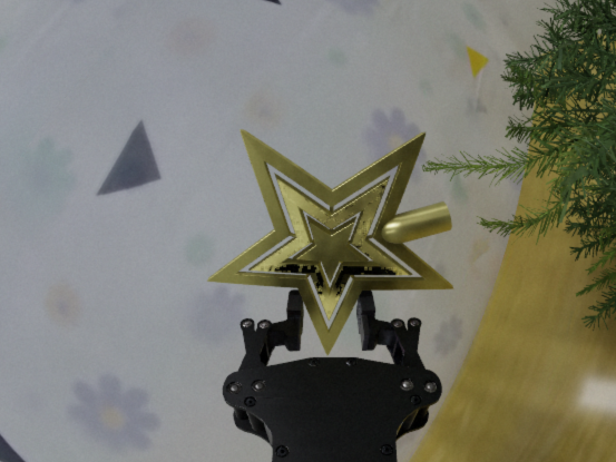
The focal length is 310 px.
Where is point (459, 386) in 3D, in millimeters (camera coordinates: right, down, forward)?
(228, 233, 385)

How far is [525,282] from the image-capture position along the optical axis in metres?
0.377

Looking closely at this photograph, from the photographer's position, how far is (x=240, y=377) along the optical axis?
0.382 feet

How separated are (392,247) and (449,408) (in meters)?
0.380

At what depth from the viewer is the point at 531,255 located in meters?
0.386

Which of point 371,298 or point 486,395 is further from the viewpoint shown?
point 486,395

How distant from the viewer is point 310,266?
0.161 metres

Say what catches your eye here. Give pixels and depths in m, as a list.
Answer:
- gold star ornament (399, 225): 0.146 m

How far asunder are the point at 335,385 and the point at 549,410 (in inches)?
13.73

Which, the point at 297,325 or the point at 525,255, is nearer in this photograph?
the point at 297,325

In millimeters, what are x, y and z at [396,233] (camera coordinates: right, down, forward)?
(43, 1, 146)

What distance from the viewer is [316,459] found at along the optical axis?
8.4cm

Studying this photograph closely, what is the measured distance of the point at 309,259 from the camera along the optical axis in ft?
0.522

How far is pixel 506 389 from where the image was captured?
31.8cm

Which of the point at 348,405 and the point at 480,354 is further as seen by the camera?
the point at 480,354

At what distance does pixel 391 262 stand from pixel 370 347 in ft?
0.151

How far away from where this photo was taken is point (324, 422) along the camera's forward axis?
98mm

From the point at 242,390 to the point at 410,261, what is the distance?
10.4 cm
